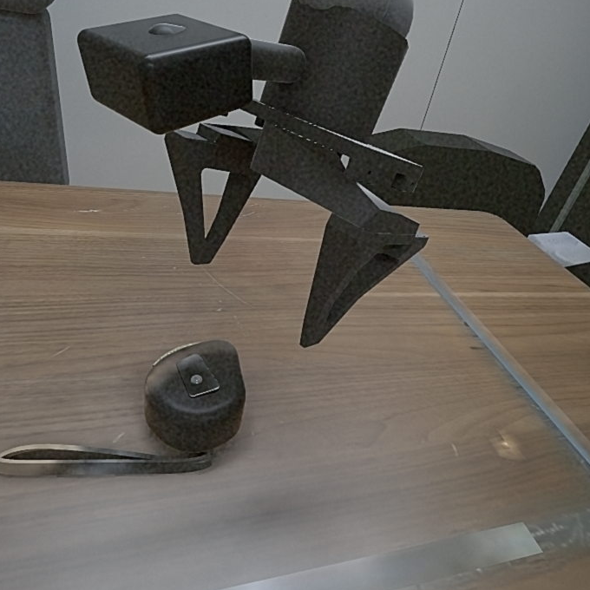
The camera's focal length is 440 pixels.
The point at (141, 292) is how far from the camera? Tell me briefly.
15.1 inches, roughly.
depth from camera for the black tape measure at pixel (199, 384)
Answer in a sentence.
The camera is 10.5 inches from the black tape measure at pixel (199, 384).
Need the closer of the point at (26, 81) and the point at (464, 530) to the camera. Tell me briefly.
Going with the point at (464, 530).
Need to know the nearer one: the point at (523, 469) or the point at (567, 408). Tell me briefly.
the point at (523, 469)
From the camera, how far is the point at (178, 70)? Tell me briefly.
Roughly 5.0 inches.
